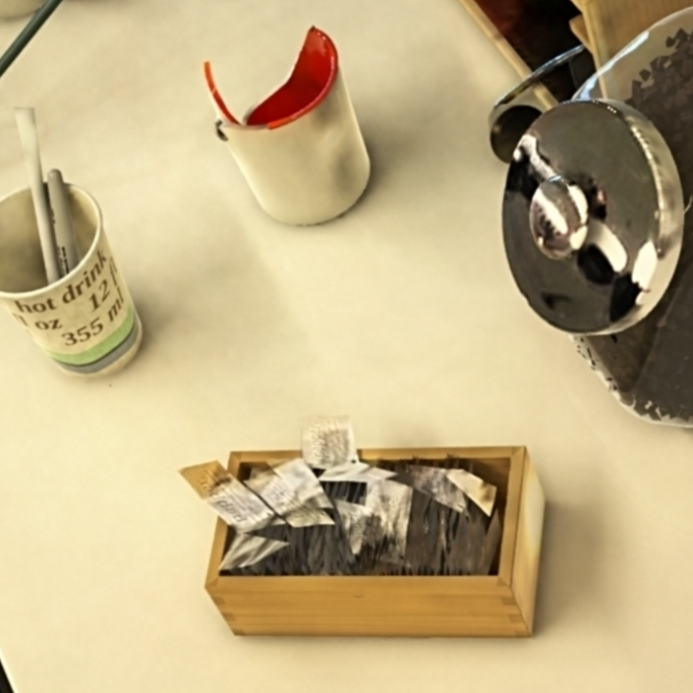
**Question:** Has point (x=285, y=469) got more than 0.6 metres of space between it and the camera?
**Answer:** yes

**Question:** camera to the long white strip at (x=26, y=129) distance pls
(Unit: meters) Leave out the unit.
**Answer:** 1.36

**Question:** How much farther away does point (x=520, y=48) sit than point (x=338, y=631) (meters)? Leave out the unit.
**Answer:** 0.21

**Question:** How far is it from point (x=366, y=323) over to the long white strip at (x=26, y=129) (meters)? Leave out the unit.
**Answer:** 0.24

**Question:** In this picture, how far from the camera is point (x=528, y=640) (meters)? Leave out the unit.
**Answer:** 1.24

